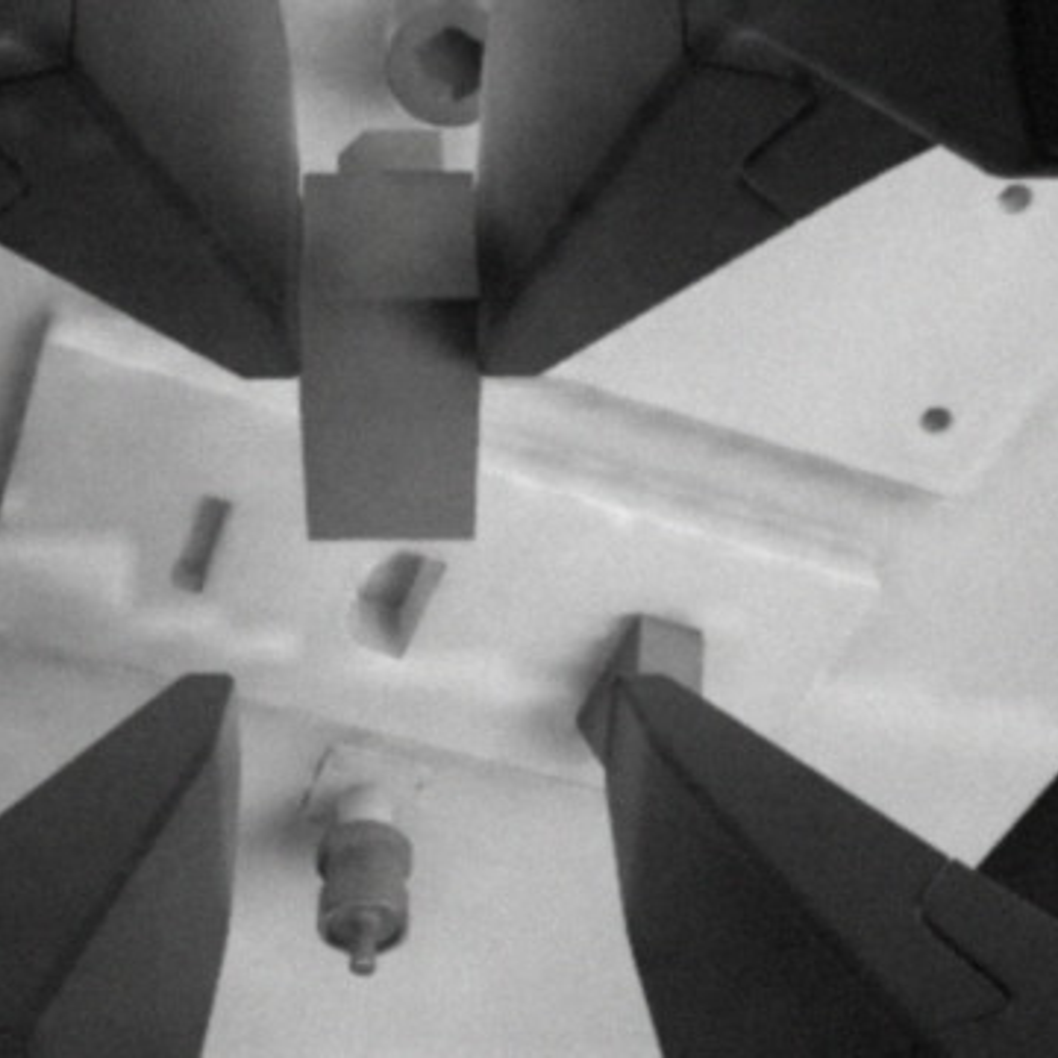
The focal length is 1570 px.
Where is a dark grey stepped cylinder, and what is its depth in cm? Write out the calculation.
Position in the image: (354, 862)
Opposite edges: (364, 820), (364, 974)
Span in the image = 974 - 820 = 154 px
Physical span ≈ 2.3 cm
Distance from the camera = focal length · physical span / span in the image = 1570 · 2.3 / 154 = 23.4 cm
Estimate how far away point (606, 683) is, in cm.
22.0
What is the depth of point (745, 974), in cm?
8.8
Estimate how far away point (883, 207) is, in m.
0.180
